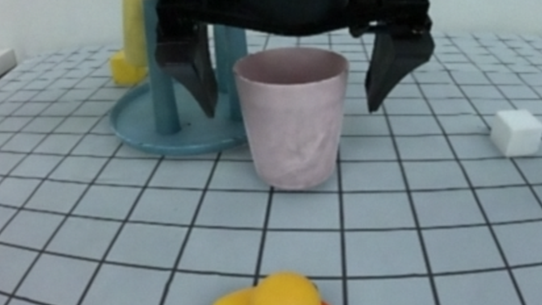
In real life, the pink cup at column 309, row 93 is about 0.104 m long.
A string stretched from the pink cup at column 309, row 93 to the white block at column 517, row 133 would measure 0.178 m.
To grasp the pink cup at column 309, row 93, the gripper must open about 0.063 m.
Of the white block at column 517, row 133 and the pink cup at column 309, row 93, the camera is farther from the white block.
